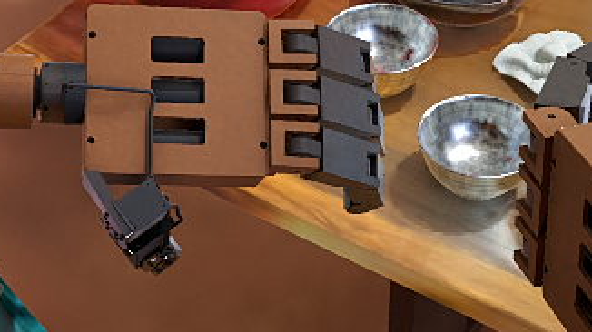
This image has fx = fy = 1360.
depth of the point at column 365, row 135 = 0.98 m
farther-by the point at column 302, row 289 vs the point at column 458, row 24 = 0.74 m
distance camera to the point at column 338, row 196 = 1.31 m
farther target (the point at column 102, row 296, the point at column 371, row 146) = the point at column 102, row 296
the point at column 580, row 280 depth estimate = 0.76 m
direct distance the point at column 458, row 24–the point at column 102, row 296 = 0.95 m
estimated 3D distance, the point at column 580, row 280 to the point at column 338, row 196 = 0.57 m
